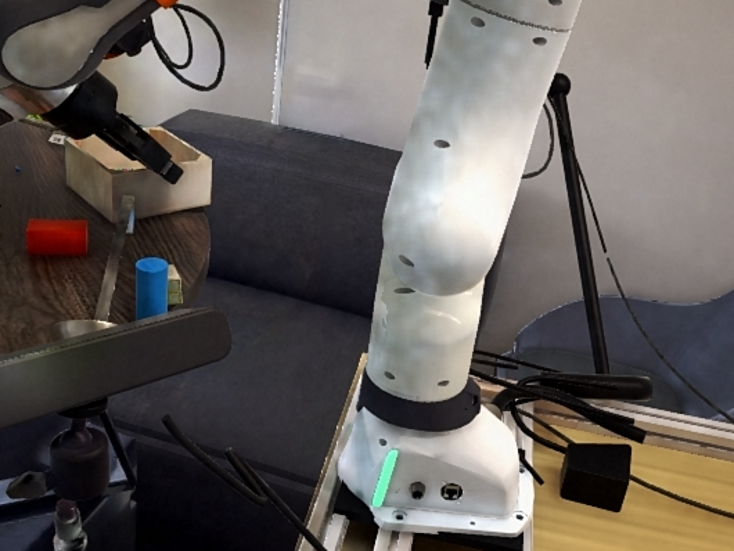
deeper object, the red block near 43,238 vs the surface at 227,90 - the surface at 227,90
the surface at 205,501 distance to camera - 1.71 m
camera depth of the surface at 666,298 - 2.21 m
